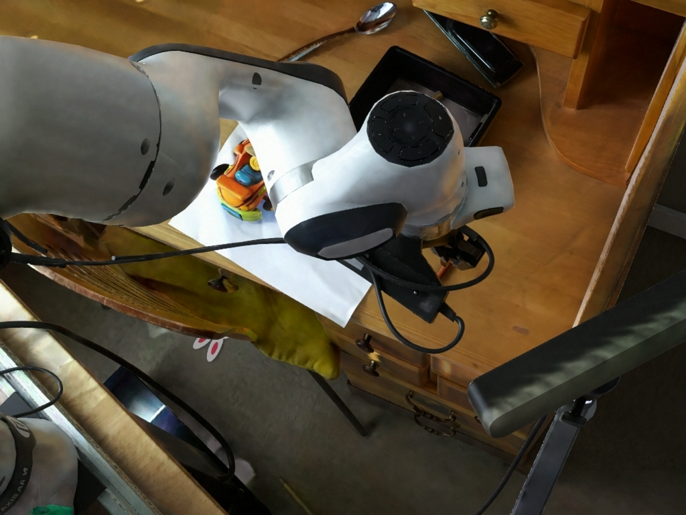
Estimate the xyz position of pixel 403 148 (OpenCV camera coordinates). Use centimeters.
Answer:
(4.9, -8.8, 72.7)

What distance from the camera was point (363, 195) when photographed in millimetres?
754

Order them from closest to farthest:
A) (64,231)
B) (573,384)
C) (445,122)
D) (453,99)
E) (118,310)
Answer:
1. (573,384)
2. (445,122)
3. (118,310)
4. (453,99)
5. (64,231)

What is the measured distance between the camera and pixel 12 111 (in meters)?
0.496

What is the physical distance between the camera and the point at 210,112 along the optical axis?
62.5cm

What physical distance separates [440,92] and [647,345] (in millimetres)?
708

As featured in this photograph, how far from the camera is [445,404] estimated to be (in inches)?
57.98

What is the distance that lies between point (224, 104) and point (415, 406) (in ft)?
2.937

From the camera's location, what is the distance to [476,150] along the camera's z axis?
875 mm

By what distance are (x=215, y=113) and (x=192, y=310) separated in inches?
35.44

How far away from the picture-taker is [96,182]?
544 millimetres

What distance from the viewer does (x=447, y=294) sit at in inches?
34.42

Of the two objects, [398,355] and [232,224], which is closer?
[232,224]

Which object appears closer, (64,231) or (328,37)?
(328,37)

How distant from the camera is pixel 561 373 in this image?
0.548m

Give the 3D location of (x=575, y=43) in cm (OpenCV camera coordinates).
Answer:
(26.1, -24.1, 101.2)

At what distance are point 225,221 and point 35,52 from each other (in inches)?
26.44
